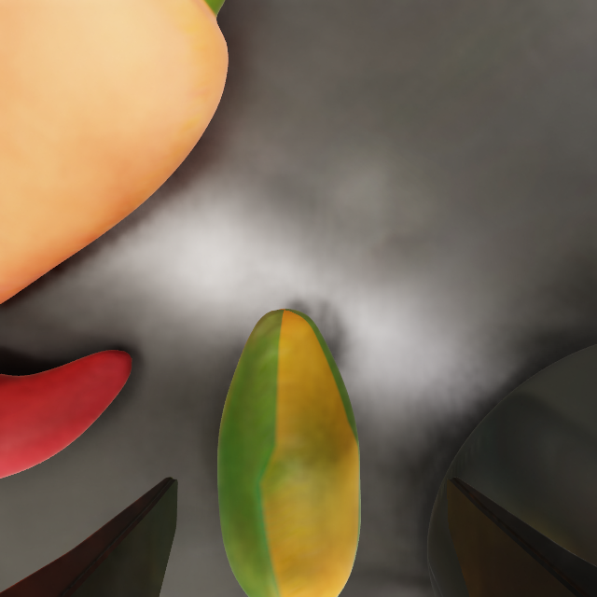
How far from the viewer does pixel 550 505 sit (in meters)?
0.097

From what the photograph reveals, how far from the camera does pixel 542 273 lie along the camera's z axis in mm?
125

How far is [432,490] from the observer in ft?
0.472

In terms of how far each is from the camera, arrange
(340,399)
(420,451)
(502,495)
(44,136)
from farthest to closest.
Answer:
1. (420,451)
2. (502,495)
3. (340,399)
4. (44,136)

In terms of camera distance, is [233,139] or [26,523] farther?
[26,523]

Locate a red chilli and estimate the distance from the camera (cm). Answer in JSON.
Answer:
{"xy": [58, 396], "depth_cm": 8.9}

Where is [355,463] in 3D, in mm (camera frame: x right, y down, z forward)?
(15, 44, 92)

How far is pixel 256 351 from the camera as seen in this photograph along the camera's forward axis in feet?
0.284

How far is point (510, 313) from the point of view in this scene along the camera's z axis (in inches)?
4.99

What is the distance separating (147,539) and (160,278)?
65 mm

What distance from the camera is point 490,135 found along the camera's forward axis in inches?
4.24

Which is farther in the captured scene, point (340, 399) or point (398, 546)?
point (398, 546)

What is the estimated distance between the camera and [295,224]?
4.12 inches

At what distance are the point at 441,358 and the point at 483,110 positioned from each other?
8.3 centimetres

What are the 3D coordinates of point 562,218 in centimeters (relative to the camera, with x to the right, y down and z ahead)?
(9.2, -2.8, 12.0)

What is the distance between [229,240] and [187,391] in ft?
0.170

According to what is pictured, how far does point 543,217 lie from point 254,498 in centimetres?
12.7

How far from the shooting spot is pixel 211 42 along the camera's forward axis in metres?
0.061
